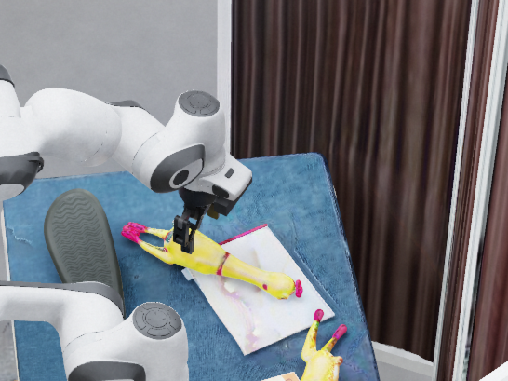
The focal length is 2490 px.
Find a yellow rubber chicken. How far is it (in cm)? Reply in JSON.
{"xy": [203, 253], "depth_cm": 436.7}
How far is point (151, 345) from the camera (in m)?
3.52
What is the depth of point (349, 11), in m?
4.40
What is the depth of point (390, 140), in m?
4.62
